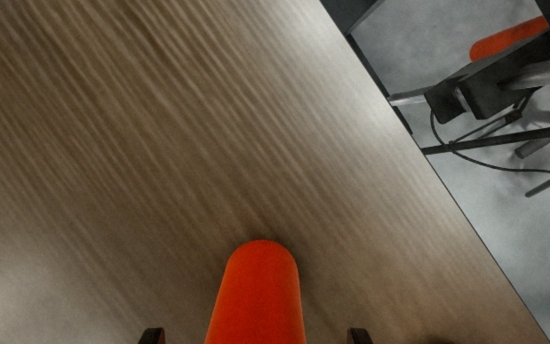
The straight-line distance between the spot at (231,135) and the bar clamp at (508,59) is 138mm.
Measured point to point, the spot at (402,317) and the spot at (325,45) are 137mm apart.
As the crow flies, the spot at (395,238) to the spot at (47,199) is 167mm.
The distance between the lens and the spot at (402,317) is 190mm.
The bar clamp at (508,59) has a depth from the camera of 181mm.
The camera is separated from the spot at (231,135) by 172mm.
